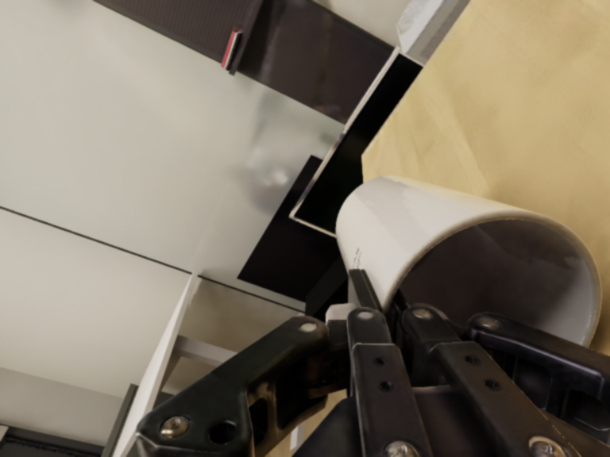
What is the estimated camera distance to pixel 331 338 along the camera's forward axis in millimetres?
123

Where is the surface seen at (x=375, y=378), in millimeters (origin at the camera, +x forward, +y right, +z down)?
(89, 15, 33)

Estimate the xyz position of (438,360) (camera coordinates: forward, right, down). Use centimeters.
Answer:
(10.0, 3.3, 3.3)

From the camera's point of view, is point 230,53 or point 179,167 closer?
point 230,53

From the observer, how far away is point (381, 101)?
1.372 meters

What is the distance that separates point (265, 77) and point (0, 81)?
0.991 metres

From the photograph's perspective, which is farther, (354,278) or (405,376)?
(354,278)

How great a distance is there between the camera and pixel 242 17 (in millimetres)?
1281

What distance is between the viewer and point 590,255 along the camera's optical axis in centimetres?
14.0

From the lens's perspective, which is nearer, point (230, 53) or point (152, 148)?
point (230, 53)

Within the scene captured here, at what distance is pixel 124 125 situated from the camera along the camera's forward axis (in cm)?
158.3

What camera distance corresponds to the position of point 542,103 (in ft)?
0.793

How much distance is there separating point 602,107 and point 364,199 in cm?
12.5

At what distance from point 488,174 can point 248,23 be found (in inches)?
46.82

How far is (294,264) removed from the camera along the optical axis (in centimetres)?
206.4

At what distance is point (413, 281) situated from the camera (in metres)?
0.253

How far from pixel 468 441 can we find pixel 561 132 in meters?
0.199

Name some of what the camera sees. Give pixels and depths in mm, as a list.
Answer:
- red white black strip (235,36): 1274 mm
